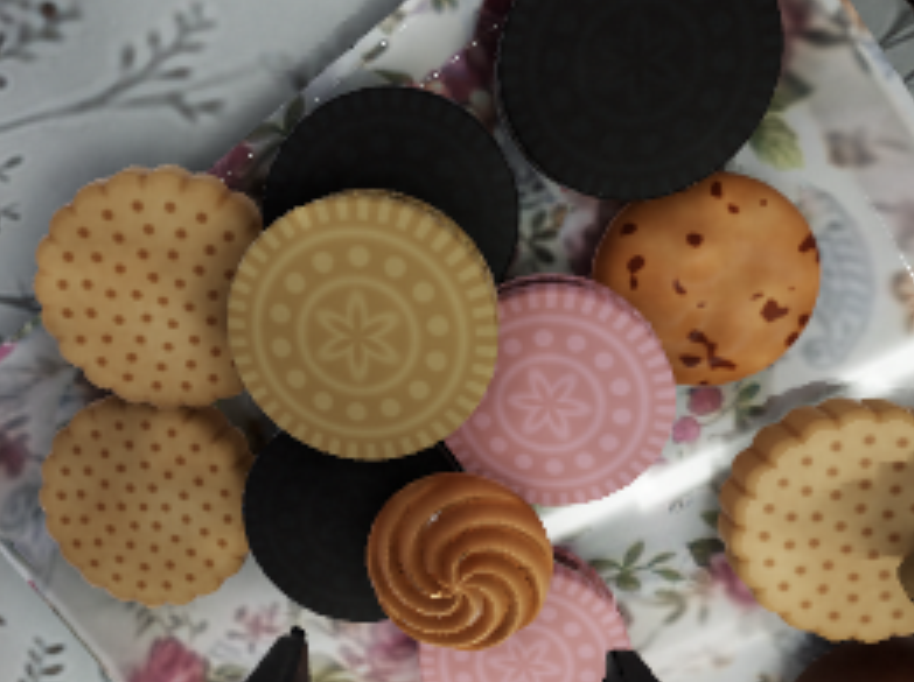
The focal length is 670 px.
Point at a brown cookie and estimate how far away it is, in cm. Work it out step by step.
Pixel: (719, 260)
Endpoints: (661, 199), (784, 354)
Size in the image = sqrt((784 - 661)**2 + (354 - 199)**2) = 198 px
True size ~ 3.9 cm
Depth = focal length * true size / size in the image = 670 * 3.9 / 198 = 13.2 cm
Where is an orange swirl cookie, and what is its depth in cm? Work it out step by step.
Pixel: (474, 575)
Endpoints: (367, 561), (553, 561)
Size in the image = 553 - 367 = 186 px
True size ~ 3.7 cm
Depth = focal length * true size / size in the image = 670 * 3.7 / 186 = 13.3 cm
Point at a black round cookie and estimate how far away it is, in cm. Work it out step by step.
Pixel: (660, 85)
Endpoints: (508, 11), (769, 98)
Size in the image = sqrt((769 - 508)**2 + (98 - 11)**2) = 275 px
True size ~ 4.8 cm
Depth = focal length * true size / size in the image = 670 * 4.8 / 275 = 11.7 cm
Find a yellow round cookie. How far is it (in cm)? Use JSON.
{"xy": [803, 557], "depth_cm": 13.5}
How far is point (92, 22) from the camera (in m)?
0.143
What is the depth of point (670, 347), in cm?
13.1
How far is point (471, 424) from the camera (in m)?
0.134
